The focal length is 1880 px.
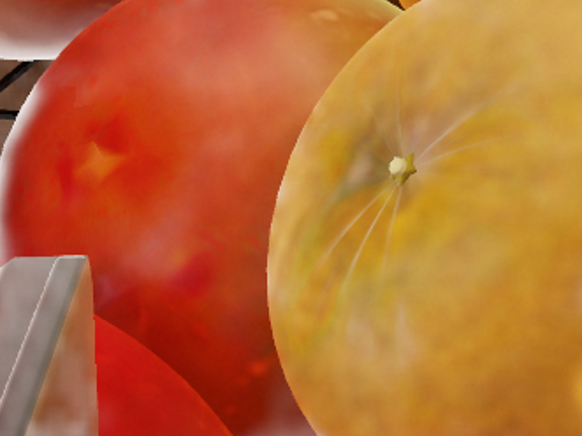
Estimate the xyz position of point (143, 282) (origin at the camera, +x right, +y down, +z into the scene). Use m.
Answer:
(-0.016, 0.007, 0.204)

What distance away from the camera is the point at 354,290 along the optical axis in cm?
16.1

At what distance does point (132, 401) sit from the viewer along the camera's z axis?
185 millimetres

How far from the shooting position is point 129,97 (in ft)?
0.69

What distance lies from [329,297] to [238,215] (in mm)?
37

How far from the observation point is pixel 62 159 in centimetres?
21.4

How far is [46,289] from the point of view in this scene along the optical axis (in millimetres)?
124

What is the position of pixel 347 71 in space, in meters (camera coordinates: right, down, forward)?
(0.005, -0.014, 0.177)

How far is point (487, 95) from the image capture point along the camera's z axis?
15.9 centimetres

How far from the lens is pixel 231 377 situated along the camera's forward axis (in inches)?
8.01

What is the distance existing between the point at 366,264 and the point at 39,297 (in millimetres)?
44

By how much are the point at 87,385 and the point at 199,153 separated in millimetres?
76

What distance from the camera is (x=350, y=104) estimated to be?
172 mm

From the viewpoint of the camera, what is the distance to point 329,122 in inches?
6.80

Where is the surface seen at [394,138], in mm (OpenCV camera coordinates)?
(9, -7, 165)
